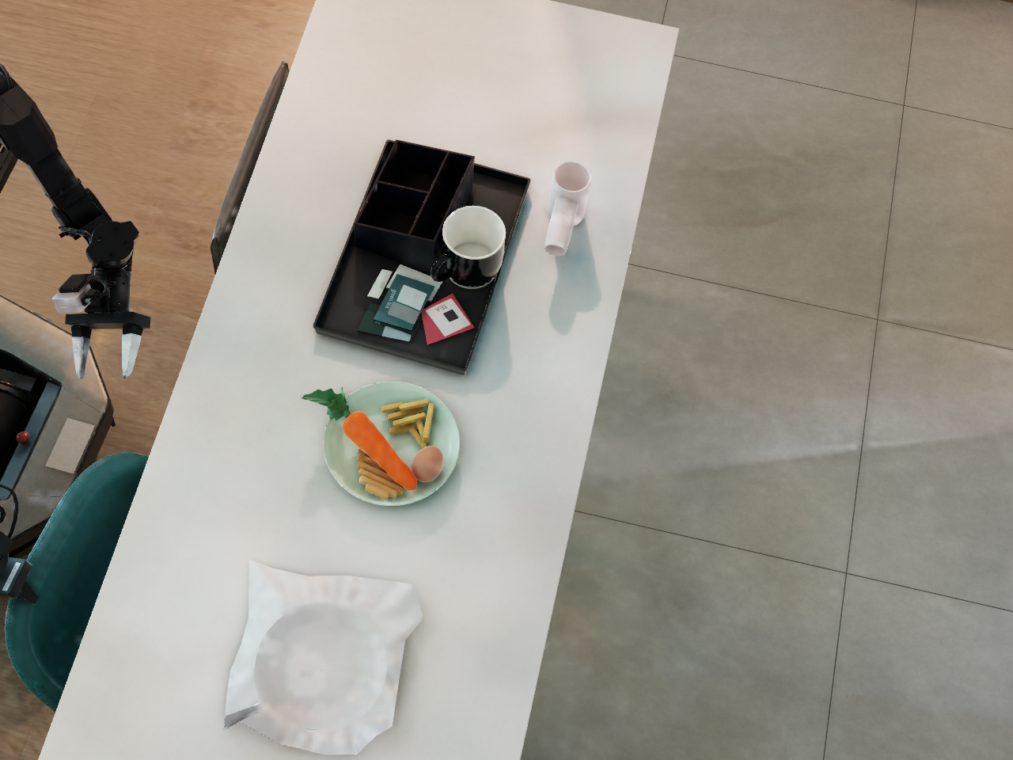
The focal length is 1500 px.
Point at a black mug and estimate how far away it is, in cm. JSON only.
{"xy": [474, 260], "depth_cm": 218.4}
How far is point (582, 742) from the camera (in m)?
2.831
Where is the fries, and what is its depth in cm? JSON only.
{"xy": [423, 438], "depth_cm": 213.2}
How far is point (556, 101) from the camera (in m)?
2.447
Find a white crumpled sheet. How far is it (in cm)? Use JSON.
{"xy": [364, 696], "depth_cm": 197.3}
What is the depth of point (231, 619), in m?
2.023
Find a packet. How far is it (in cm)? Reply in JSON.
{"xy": [406, 306], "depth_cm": 224.1}
